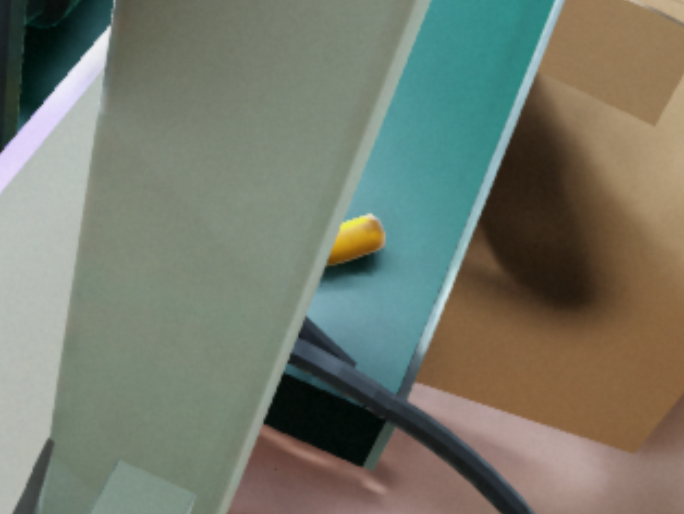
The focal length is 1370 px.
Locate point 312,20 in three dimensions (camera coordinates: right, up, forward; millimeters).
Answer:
(-4, 34, 201)

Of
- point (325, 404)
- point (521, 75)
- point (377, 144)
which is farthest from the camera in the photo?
point (521, 75)

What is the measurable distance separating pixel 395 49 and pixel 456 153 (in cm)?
20.5

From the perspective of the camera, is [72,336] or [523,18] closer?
[72,336]

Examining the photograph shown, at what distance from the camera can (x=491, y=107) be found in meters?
0.422

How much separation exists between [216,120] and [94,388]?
0.092 meters

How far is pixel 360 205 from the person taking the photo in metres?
0.384

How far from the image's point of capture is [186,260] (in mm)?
250

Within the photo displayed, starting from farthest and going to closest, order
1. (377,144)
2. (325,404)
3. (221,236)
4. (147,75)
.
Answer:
(377,144), (325,404), (221,236), (147,75)

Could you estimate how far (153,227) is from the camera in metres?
0.246

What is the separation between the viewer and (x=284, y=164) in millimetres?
224

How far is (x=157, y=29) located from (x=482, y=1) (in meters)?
0.257

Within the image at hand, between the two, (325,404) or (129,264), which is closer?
(129,264)

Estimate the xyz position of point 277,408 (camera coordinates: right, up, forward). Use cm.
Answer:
(-1.7, -3.9, 35.4)

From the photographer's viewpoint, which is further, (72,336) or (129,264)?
(72,336)

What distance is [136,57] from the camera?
218 millimetres

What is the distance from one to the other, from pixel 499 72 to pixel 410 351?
0.116 m

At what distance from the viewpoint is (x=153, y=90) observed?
0.222 metres

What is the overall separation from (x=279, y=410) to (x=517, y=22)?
0.166 metres

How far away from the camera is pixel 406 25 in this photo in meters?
0.199

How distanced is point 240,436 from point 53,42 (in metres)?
0.160

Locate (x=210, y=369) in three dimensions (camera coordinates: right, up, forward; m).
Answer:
(-0.026, -0.022, 0.272)

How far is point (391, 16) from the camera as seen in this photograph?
7.72 inches
